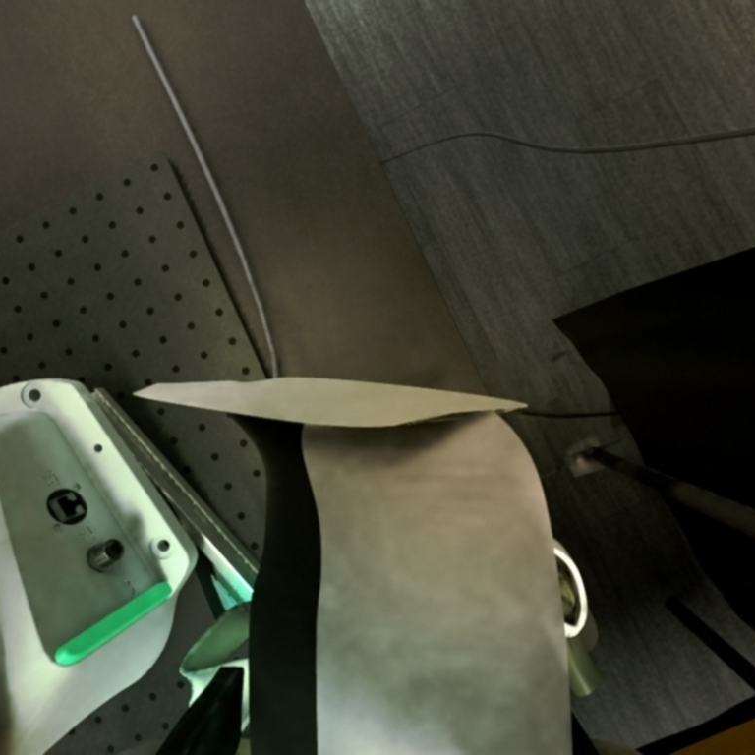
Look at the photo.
Input: How far should I advance the hand so its fingertips are level with the spot at pixel (567, 639)?
(a) 0.094 m
(b) 0.157 m
(c) 0.262 m
(d) 0.437 m
Output: (b) 0.157 m
Input: How far should I advance the hand so its fingertips are level with the spot at pixel (27, 736)?
(a) 0.058 m
(b) 0.028 m
(c) 0.120 m
(d) 0.014 m
Output: (a) 0.058 m
Input: How far should I advance the hand so its fingertips are level with the spot at pixel (103, 698)?
(a) 0.215 m
(b) 0.115 m
Output: (b) 0.115 m
Input: how much to nudge the hand left or right for the spot at pixel (103, 698)
(a) 0.169 m right
(b) 0.169 m left
Output: (b) 0.169 m left
Input: Could you tell me how far to the left or right the spot at pixel (567, 639) is from the fingers?
(a) 0.129 m left
(b) 0.129 m right
Output: (b) 0.129 m right
Input: Horizontally speaking, is the spot at pixel (27, 736) right of the tool tip?
(a) No
(b) Yes
Output: (a) No
Input: My camera shows the spot at pixel (27, 736); should I move up or down in this frame to point straight at it?
(a) up
(b) down
Output: (b) down
